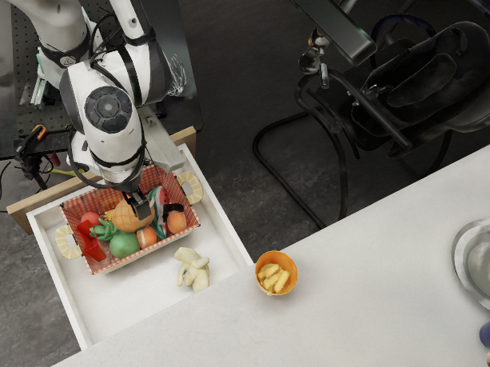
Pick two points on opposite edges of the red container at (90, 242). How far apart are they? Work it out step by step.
Actual span ≈ 9.6 cm
Opposite edges: (81, 223), (100, 261)
Apparent span = √((100 − 81)² + (261 − 223)²) = 42 px
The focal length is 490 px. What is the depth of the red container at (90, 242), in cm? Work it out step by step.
Distance from the camera = focal length × actual span ÷ apparent span = 490 × 9.6 ÷ 42 = 112.0 cm
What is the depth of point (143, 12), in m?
0.742
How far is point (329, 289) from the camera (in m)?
0.965
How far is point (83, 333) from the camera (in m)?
1.012
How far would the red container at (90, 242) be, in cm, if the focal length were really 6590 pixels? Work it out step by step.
Distance from the camera = focal length × actual span ÷ apparent span = 6590 × 9.6 ÷ 42 = 1506.3 cm
